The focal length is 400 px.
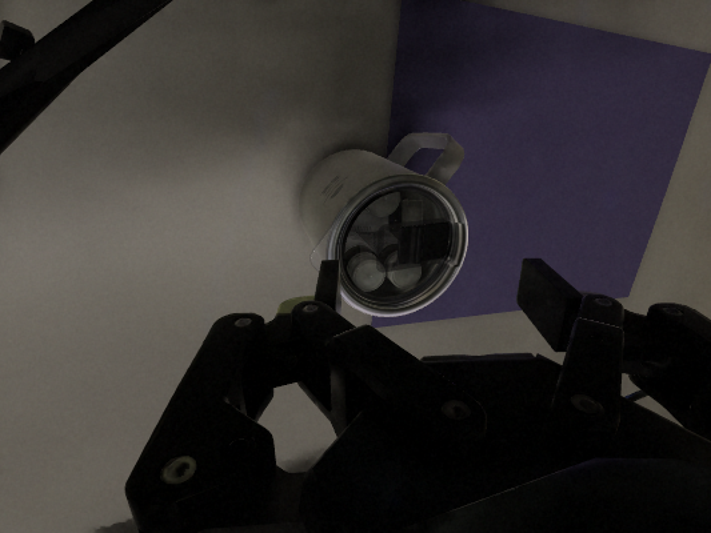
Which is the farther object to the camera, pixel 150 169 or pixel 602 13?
pixel 602 13

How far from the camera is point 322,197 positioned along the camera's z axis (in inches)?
9.59

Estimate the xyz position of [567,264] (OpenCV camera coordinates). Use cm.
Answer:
(22.5, -0.2, 41.1)

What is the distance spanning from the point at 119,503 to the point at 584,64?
54.3cm

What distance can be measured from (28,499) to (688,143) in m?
0.684

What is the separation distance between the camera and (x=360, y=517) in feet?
0.209

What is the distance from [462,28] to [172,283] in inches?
10.93

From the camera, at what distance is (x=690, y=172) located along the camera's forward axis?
0.419 meters

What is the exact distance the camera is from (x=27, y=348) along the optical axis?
0.944ft

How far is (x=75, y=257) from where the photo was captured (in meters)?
0.274

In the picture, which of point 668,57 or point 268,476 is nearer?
point 268,476

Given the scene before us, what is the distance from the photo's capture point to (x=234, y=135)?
273 mm

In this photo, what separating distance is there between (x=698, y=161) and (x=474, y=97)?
303mm

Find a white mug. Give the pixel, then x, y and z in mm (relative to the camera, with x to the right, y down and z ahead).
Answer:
(327, 201), at (-15, -37, 232)

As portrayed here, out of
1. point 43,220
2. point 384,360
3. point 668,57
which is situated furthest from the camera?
point 668,57

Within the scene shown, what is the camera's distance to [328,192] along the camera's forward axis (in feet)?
0.781

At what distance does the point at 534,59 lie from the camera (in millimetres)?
311

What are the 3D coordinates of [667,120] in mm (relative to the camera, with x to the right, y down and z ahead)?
(308, -144, 377)
